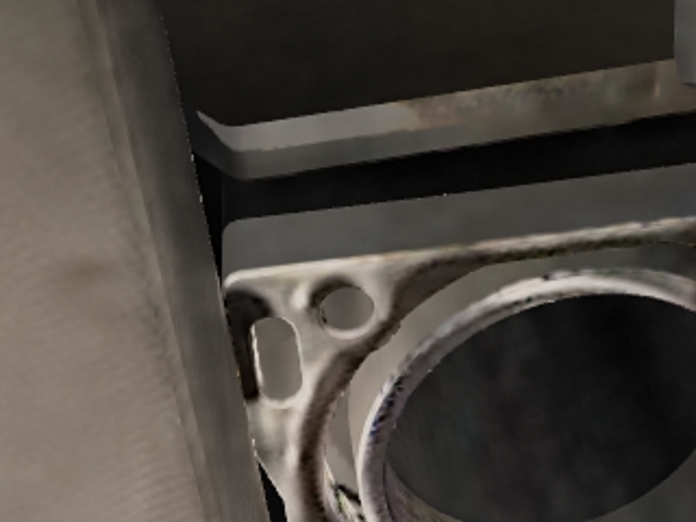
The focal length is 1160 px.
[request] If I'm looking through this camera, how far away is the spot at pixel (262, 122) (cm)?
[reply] 24.0 cm.
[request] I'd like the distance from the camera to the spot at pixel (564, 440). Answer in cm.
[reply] 31.3 cm.
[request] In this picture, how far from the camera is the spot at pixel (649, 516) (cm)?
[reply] 27.9 cm.
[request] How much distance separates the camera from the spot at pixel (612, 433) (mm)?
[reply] 306 mm.
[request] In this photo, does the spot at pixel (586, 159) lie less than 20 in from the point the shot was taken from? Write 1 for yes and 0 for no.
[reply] 1
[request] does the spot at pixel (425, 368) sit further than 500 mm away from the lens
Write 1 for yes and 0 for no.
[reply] 0
